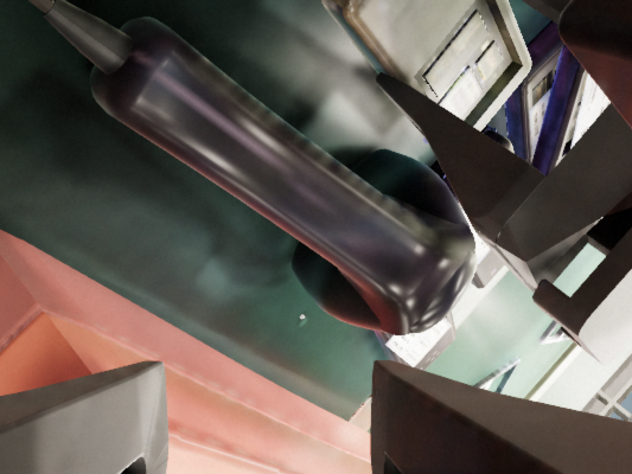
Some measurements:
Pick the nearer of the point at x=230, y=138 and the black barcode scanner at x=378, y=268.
the point at x=230, y=138
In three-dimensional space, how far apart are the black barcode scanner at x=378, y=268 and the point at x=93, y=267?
~3.5 inches
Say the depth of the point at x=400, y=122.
~12.1 inches
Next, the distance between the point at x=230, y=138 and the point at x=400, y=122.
~5.5 inches
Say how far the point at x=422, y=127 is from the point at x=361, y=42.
~1.2 inches
